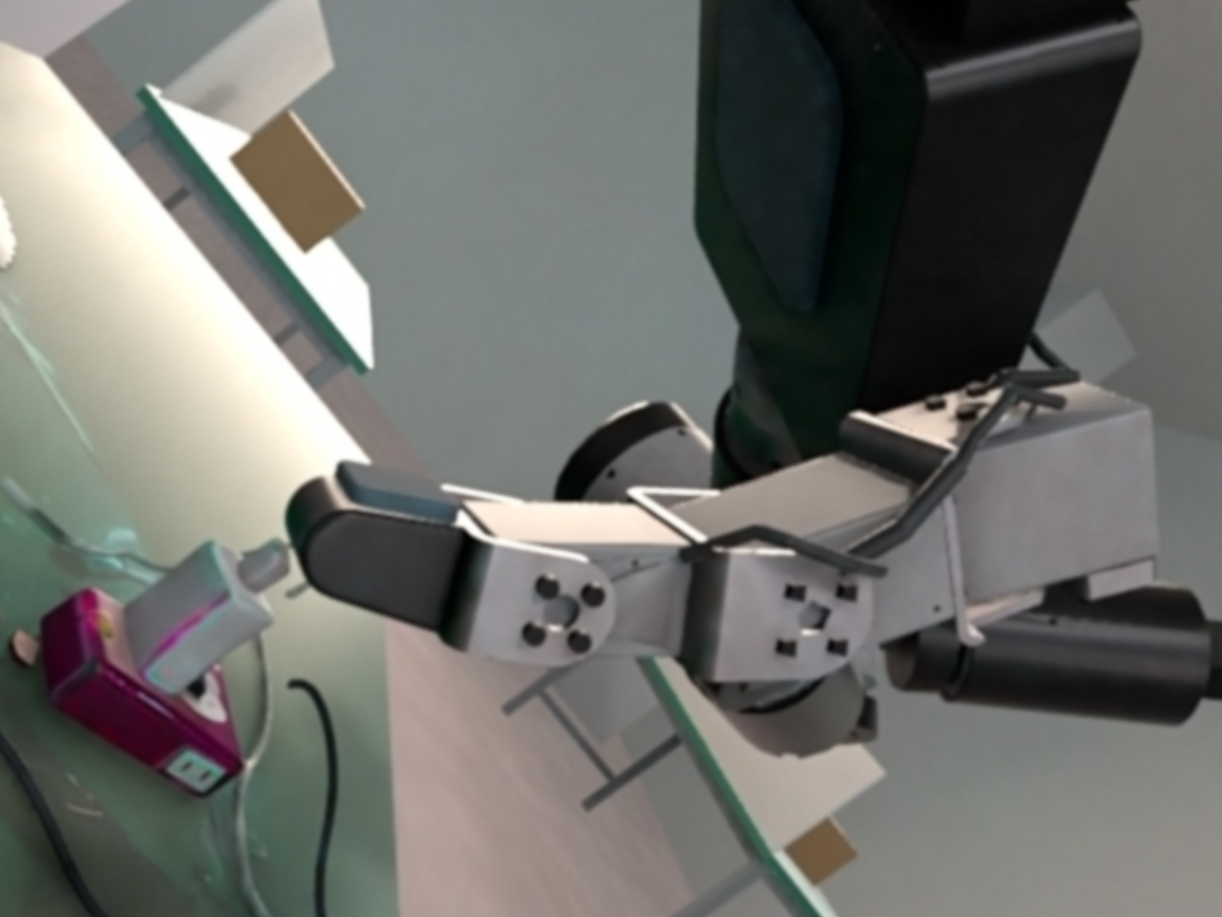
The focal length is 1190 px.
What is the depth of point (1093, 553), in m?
0.222
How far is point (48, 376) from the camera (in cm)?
74.2
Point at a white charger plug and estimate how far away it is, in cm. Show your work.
Pixel: (230, 606)
Opposite edges: (132, 660), (288, 547)
Span in the image = √((288 - 132)² + (660 - 547)²) = 193 px
Real span ≈ 8.0 cm
Depth = focal length · real span / span in the image = 1190 · 8.0 / 193 = 49.3 cm
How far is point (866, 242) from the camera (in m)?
0.210
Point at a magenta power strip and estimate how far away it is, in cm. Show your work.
Pixel: (147, 724)
Opposite edges: (39, 625), (242, 754)
Span in the image = √((242 - 39)² + (754 - 625)²) = 241 px
Real span ≈ 10.7 cm
Depth = focal length · real span / span in the image = 1190 · 10.7 / 241 = 52.8 cm
